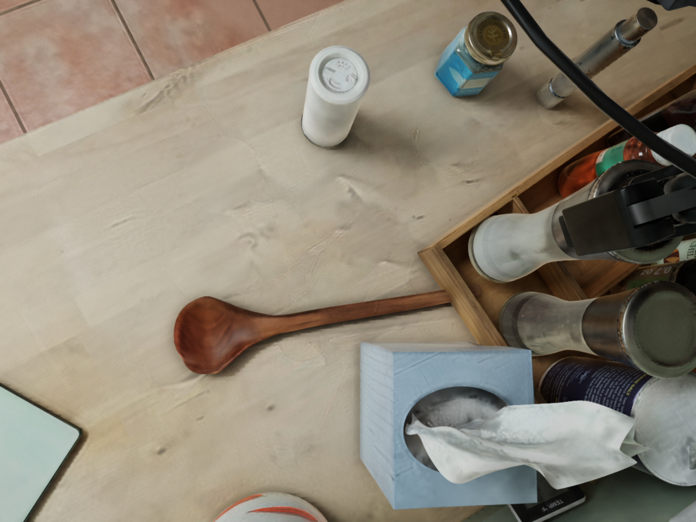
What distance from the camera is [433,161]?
1.759ft

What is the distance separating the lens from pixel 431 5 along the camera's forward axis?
555 mm

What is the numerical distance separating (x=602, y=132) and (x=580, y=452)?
0.344 m

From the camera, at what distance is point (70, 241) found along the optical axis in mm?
474

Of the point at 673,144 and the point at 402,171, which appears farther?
the point at 402,171

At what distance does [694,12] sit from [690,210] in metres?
0.538

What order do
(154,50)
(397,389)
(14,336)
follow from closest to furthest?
(397,389) < (14,336) < (154,50)

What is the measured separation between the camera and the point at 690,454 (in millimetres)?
382

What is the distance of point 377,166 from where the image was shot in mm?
526

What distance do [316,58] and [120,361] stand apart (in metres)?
0.322

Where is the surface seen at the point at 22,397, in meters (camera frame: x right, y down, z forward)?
(-0.289, 0.121, 0.449)

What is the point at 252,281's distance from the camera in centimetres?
49.5

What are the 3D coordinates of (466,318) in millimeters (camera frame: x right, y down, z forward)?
(118, 57, 506)

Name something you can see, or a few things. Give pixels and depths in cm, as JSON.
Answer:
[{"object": "white tissue", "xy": [576, 436], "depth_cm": 30.3}, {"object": "tall salt shaker", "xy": [521, 253], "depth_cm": 41.8}, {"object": "brown wooden spoon", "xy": [210, 333], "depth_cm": 47.9}, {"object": "white shaker bottle", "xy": [329, 81], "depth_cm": 41.4}, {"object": "metal cylinder", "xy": [596, 60], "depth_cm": 46.3}, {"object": "tall pepper grinder", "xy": [530, 321], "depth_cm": 46.9}]

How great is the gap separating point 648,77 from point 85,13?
1.438m

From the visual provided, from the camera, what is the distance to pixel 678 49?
59.6 centimetres

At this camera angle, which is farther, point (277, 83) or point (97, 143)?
point (277, 83)

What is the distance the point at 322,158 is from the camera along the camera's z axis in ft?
1.701
